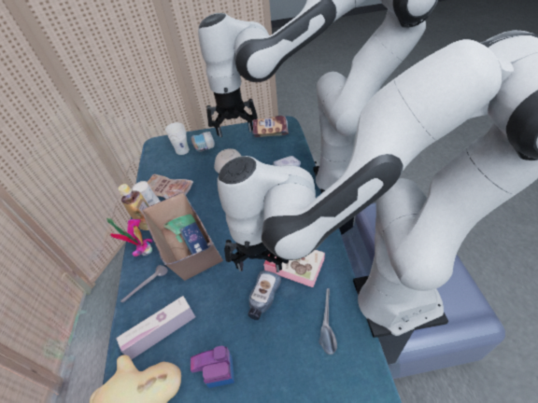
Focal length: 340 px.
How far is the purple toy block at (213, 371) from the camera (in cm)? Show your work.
Real size ≈ 7.2 cm
Edges: (202, 374), (232, 368)
Size in the image = √((232 − 202)² + (374 − 368)²) = 31 px
Depth = focal length × real size / size in the image = 340 × 7.2 / 31 = 79.0 cm
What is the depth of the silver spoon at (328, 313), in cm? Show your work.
Real size ≈ 18.4 cm
Edges: (328, 288), (328, 354)
Size in the image = 354 − 288 = 66 px
Depth = focal length × real size / size in the image = 340 × 18.4 / 66 = 94.8 cm
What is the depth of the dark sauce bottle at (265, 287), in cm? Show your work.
Real size ≈ 11.6 cm
Edges: (256, 308), (272, 272)
Size in the image = √((272 − 256)² + (308 − 272)²) = 39 px
Depth = focal length × real size / size in the image = 340 × 11.6 / 39 = 101.1 cm
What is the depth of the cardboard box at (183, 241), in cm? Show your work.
Real size ≈ 27.6 cm
Edges: (162, 200), (199, 273)
Size in the image = √((199 − 162)² + (273 − 200)²) = 82 px
Depth = focal length × real size / size in the image = 340 × 27.6 / 82 = 114.4 cm
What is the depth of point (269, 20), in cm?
174.3
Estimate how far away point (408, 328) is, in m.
0.900
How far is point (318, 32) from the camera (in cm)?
79.4
